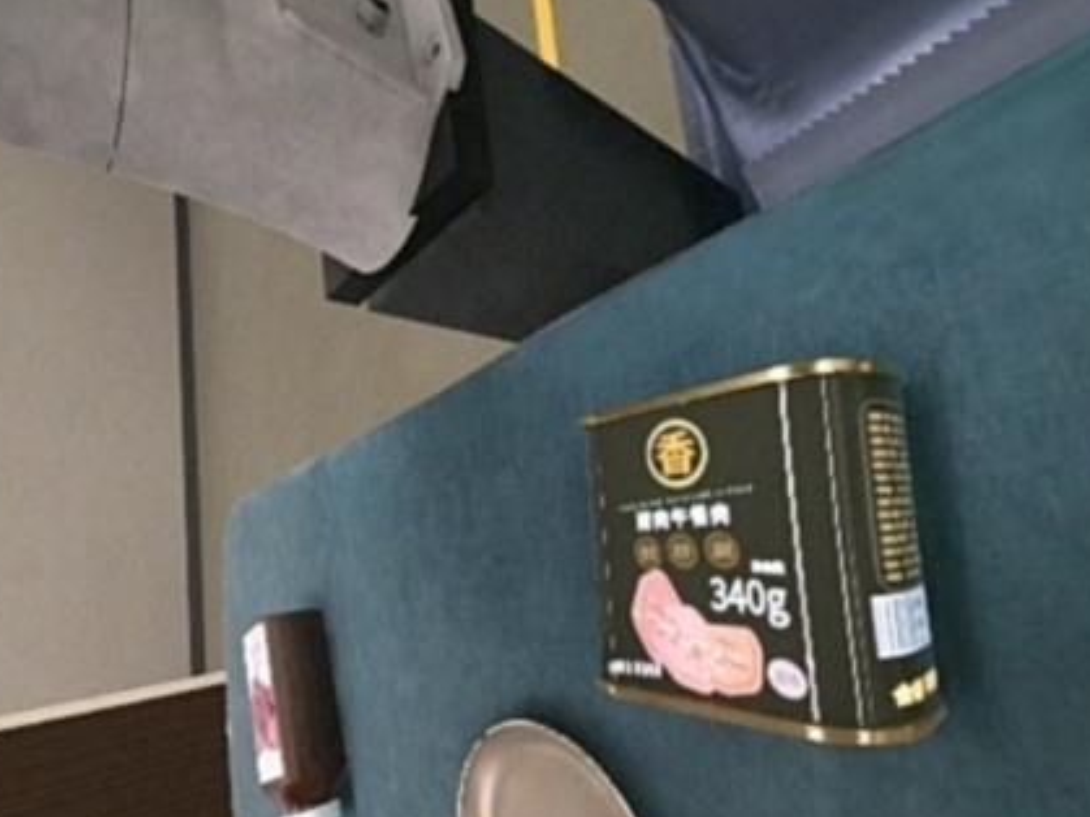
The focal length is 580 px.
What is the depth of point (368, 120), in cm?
30.3
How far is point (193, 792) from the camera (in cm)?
110.6
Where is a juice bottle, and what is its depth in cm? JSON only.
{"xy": [308, 766], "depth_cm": 41.9}
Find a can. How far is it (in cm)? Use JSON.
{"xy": [745, 599], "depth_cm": 15.1}
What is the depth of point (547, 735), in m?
0.270
